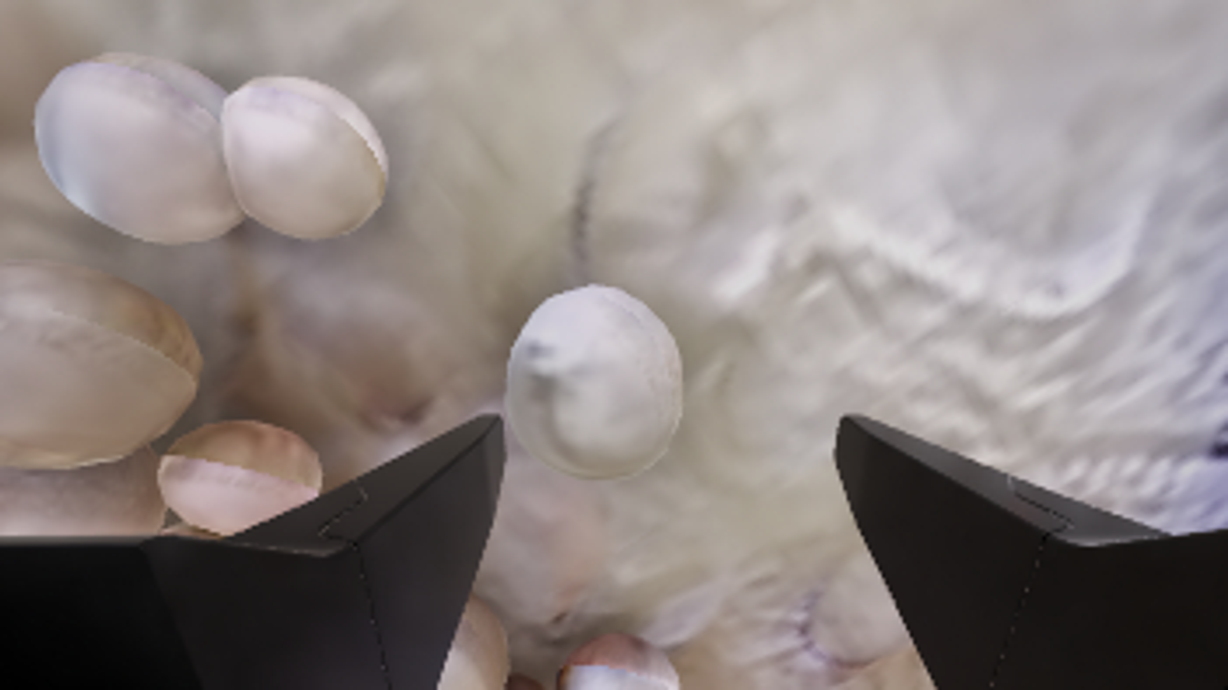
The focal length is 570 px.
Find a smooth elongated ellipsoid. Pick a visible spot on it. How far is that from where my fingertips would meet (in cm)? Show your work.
Where the fingertips would meet: at (673, 441), depth ≈ 11.5 cm
Smooth elongated ellipsoid: at (19, 327), depth ≈ 11.2 cm
Forward = object depth − fingertip depth = 11.2 − 11.5 = -0.3 cm
Right of the fingertips ≈ -12.9 cm
Down from the fingertips ≈ -2.2 cm
Distance = √(forward² + right² + down²) = √((-0.3)² + (-12.9)² + (-2.2)²) = 13.1 cm
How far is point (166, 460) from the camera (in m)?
0.144
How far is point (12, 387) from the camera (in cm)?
11.2
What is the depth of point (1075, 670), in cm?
6.2
